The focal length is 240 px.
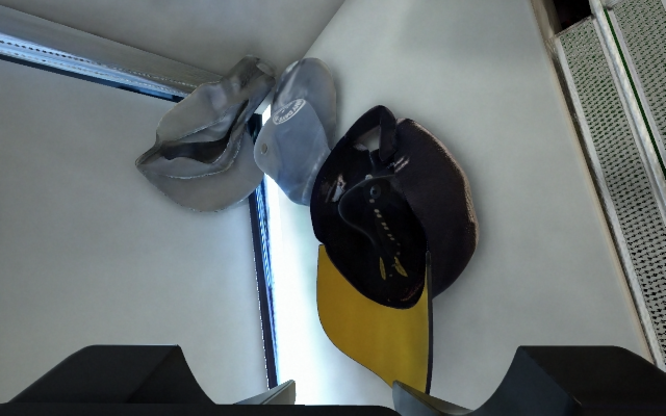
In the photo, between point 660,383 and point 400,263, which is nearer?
point 660,383

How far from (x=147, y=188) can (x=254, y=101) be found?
0.227 m

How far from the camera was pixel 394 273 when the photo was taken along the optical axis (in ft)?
0.798

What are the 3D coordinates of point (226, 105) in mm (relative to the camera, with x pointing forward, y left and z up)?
(357, 162, 156)

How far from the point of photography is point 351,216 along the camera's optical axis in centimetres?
25.8

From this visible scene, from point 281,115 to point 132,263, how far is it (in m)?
0.304

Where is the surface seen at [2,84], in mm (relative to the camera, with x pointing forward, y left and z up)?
(322, 452, 169)

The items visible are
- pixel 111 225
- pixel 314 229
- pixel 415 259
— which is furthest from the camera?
pixel 111 225

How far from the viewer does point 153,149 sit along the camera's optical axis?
1.182 ft

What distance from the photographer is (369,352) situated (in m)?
0.252

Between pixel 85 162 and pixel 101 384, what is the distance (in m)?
0.465

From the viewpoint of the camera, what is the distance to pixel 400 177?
0.212 meters

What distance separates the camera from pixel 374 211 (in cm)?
22.8

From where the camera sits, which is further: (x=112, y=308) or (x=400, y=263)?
(x=112, y=308)

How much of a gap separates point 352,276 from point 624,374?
253 millimetres

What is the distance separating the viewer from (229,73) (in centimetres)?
34.8

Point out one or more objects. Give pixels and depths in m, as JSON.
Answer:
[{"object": "grey hat", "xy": [214, 117], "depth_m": 0.360}, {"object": "black cap", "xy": [376, 226], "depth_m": 0.238}, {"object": "light blue cap", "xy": [307, 115], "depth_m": 0.308}]

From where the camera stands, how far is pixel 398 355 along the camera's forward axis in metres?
0.217
